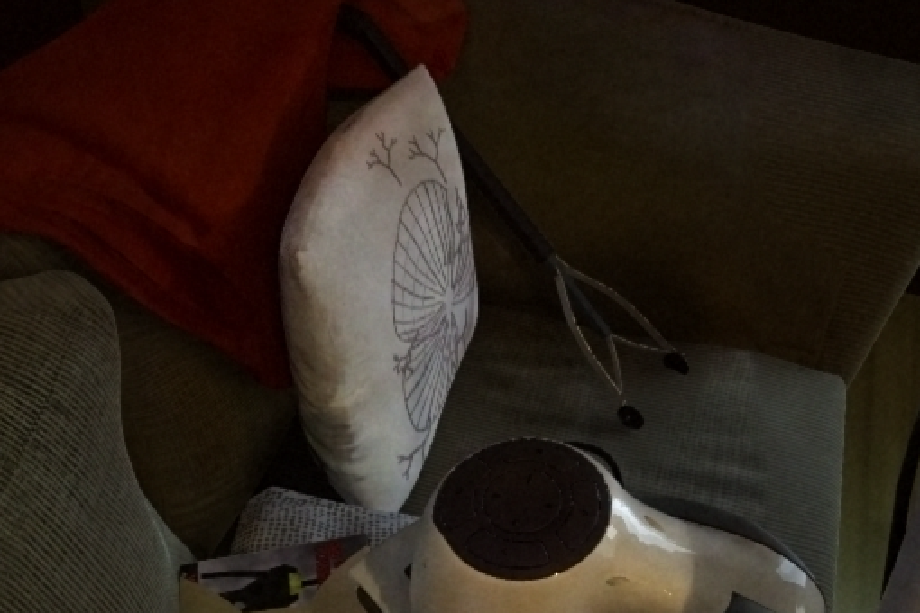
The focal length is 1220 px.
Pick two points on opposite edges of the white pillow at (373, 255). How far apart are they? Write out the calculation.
Physical size ≈ 41.1 cm
Endpoints: (356, 111), (404, 501)
Size in the image = √((404 − 356)² + (501 − 111)²) = 393 px
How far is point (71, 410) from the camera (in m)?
0.904
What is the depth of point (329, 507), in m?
1.174
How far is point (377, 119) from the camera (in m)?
1.139
